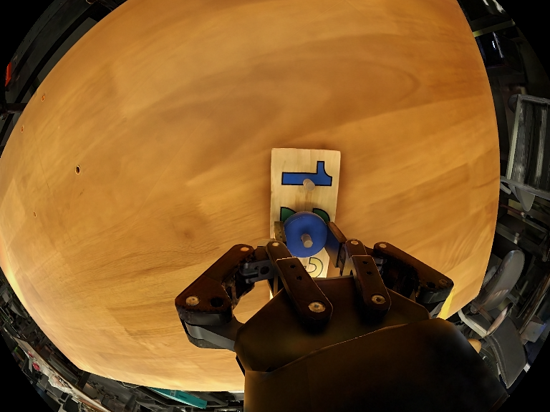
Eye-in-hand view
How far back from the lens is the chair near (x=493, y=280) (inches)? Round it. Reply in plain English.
The chair near (x=493, y=280) is at a depth of 28 in.
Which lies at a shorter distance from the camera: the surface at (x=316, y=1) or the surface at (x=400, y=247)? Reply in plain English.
When the surface at (x=316, y=1) and the surface at (x=400, y=247) are compared by distance to the camera, the closer is the surface at (x=316, y=1).
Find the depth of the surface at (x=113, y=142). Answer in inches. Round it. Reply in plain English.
Measured from the camera, the surface at (x=113, y=142) is 6 in away.
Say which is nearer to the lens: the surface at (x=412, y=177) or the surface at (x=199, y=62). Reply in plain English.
Of the surface at (x=412, y=177) and the surface at (x=199, y=62), the lower depth value goes to the surface at (x=199, y=62).
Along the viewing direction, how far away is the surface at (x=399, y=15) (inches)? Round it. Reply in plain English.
The camera sees the surface at (x=399, y=15) at a depth of 5 in.
